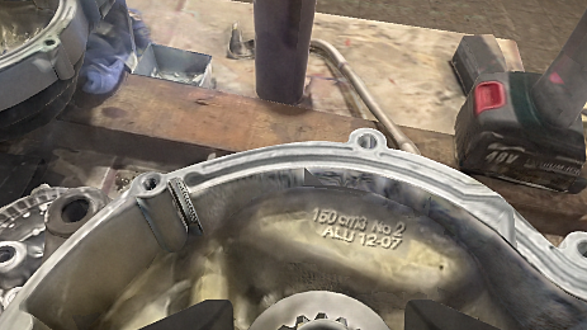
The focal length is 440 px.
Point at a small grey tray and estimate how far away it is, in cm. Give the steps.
Location: (181, 57)
Opposite edges: (140, 57), (211, 71)
Apparent size = sqrt((211 - 140)**2 + (71 - 57)**2) = 72 px
Actual size ~ 6.5 cm
Depth = focal length * actual size / apparent size = 440 * 6.5 / 72 = 39.7 cm
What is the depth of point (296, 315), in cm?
7.6
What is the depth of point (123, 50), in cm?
40.5
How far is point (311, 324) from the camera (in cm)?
6.9
